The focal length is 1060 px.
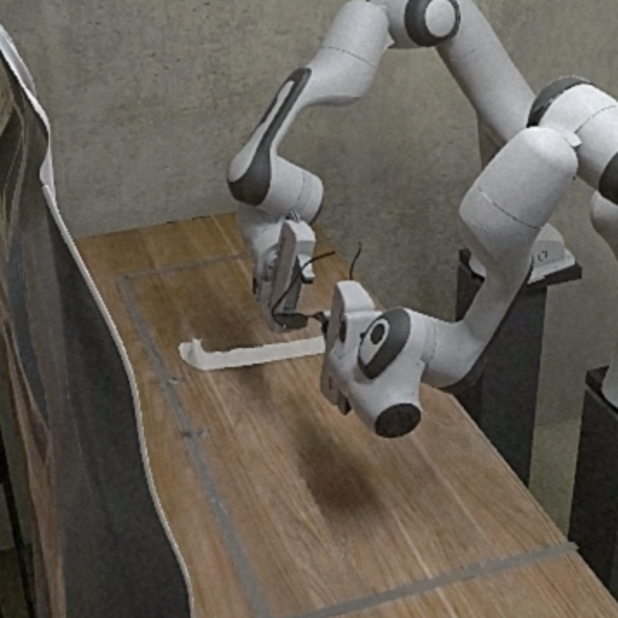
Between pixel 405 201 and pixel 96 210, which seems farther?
pixel 405 201

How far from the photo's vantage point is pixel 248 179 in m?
1.77

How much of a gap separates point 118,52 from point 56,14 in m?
0.16

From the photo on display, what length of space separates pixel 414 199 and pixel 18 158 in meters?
1.69

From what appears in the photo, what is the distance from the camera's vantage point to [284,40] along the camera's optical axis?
2.39m

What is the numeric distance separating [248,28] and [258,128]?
63.3cm

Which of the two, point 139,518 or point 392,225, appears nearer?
point 139,518

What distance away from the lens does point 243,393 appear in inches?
75.54

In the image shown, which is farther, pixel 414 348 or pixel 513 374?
pixel 513 374

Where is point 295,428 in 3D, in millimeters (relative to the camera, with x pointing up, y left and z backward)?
(-204, 24, -1829)

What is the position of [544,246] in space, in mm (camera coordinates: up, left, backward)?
(130, -491, -2206)

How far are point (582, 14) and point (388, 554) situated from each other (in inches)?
62.83

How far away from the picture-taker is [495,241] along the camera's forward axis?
1.40m

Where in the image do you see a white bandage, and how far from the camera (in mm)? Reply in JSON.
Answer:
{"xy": [293, 348], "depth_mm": 2038}

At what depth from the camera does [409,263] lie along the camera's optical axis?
2.79 m

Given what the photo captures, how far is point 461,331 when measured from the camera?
5.095ft

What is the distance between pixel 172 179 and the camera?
247.2 cm

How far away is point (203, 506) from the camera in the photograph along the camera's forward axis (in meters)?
1.67
